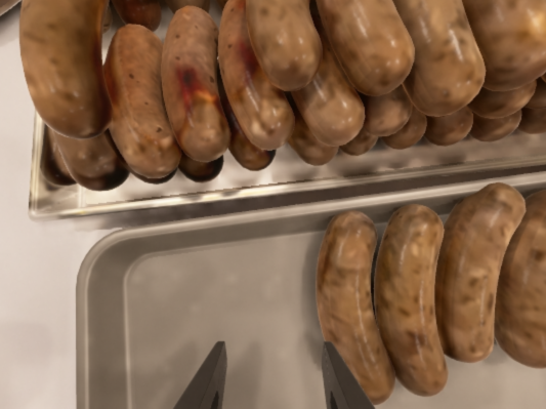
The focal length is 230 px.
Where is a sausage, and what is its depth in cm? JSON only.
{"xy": [292, 29], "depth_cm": 10.1}
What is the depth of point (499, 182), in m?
0.145
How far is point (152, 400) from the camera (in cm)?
15.2
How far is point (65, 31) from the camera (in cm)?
10.8
